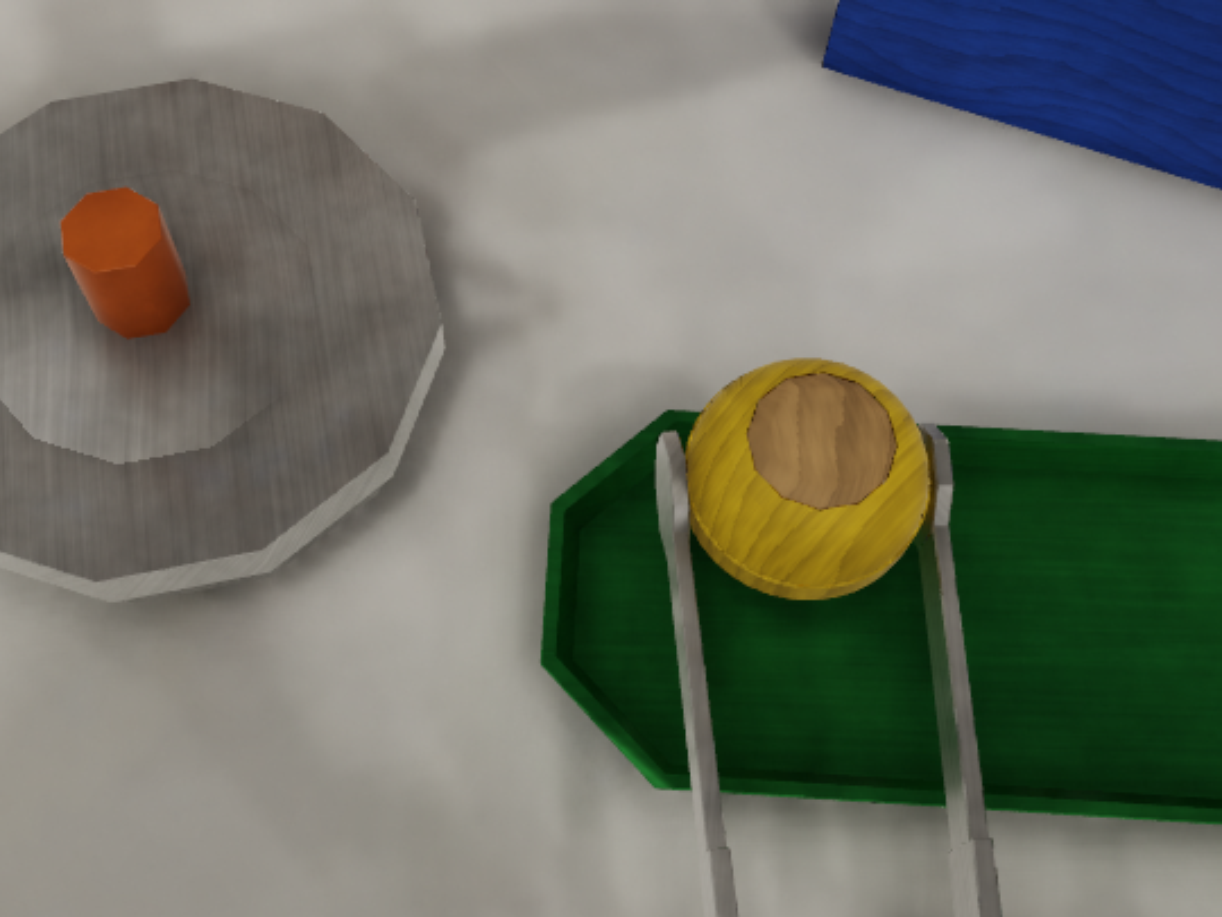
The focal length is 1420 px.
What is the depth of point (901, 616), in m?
0.248
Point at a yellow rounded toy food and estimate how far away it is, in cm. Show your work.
Position in the image: (784, 492)
Opposite edges: (687, 478), (930, 478)
Span in the image = 930 − 687 = 243 px
Physical span ≈ 3.4 cm
Depth = focal length × physical span / span in the image = 1420 × 3.4 / 243 = 19.9 cm
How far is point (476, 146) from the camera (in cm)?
29.4
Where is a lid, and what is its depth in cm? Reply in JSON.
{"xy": [71, 410], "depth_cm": 24.2}
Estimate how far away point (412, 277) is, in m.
0.255
